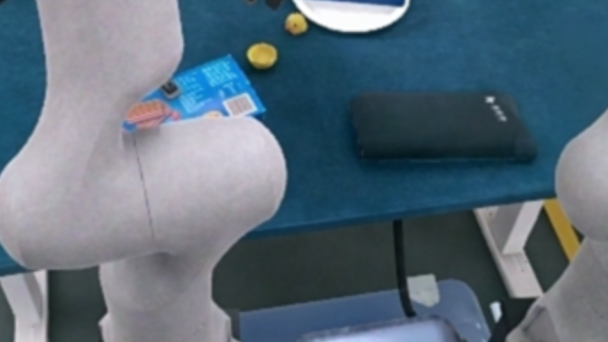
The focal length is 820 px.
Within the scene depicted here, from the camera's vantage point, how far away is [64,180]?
63.8cm

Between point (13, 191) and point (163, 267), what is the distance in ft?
0.550

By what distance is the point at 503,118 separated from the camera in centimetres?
123.8

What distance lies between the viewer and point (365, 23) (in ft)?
4.523

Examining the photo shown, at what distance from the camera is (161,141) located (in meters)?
0.679

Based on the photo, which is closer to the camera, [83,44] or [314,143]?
[83,44]

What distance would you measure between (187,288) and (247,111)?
0.346 metres

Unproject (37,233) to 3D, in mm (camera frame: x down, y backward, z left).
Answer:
(51, -648, 215)

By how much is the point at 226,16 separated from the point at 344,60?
0.727 ft

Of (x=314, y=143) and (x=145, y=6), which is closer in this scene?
(x=145, y=6)

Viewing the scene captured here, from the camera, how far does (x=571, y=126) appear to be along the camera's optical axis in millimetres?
1260

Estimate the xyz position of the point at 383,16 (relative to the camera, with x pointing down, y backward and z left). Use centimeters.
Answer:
(-26.3, -139.2, -13.4)

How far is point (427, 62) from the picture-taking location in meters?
1.331

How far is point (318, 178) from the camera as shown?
1170 millimetres

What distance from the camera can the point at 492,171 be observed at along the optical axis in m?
1.196

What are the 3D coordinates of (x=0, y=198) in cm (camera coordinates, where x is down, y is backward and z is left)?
(2.2, -65.3, 24.8)

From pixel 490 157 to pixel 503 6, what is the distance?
1.197ft

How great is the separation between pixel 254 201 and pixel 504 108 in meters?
0.675

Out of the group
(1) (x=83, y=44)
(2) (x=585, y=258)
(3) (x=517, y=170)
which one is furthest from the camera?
(3) (x=517, y=170)

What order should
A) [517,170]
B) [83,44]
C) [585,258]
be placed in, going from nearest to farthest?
[83,44]
[585,258]
[517,170]

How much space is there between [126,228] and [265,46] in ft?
2.294

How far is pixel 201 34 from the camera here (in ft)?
4.418
